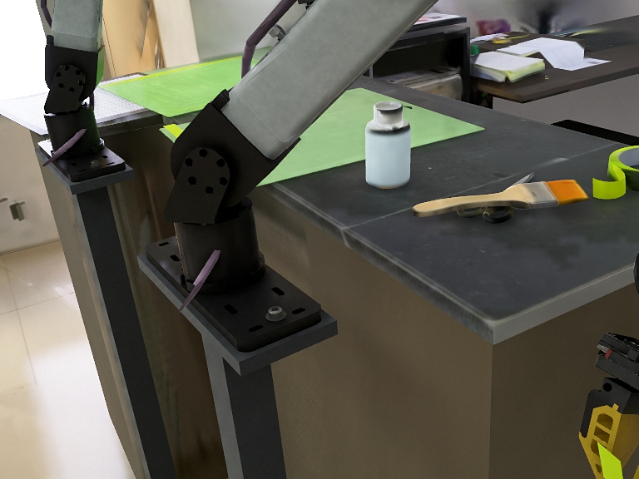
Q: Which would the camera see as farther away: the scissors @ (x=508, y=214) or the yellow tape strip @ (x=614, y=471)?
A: Between the yellow tape strip @ (x=614, y=471) and the scissors @ (x=508, y=214), the one that lies farther from the camera is the scissors.
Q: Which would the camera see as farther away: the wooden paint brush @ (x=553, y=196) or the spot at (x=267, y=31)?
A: Between the spot at (x=267, y=31) and the wooden paint brush @ (x=553, y=196), the one that lies farther from the camera is the wooden paint brush @ (x=553, y=196).
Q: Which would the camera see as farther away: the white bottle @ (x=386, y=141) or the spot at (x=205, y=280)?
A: Between the spot at (x=205, y=280) and the white bottle @ (x=386, y=141), the one that lies farther from the camera is the white bottle @ (x=386, y=141).
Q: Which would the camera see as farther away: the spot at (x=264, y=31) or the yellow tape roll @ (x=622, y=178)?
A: Between the yellow tape roll @ (x=622, y=178) and the spot at (x=264, y=31), the one that lies farther from the camera is the yellow tape roll @ (x=622, y=178).
